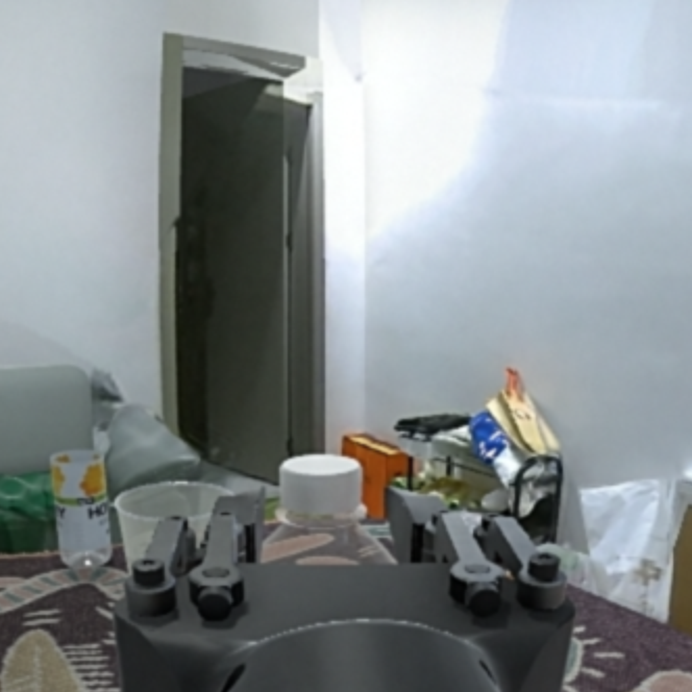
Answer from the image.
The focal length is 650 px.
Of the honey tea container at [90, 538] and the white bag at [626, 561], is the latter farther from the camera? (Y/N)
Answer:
Y
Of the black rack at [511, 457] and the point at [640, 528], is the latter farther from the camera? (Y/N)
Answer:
N
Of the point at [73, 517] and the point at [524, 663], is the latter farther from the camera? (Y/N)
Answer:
N
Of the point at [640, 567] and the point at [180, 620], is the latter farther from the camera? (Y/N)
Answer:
N
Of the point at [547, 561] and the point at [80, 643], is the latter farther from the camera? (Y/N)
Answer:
Y
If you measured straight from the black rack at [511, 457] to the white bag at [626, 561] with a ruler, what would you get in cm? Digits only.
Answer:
52.7
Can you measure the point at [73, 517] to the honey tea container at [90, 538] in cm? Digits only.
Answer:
2.9
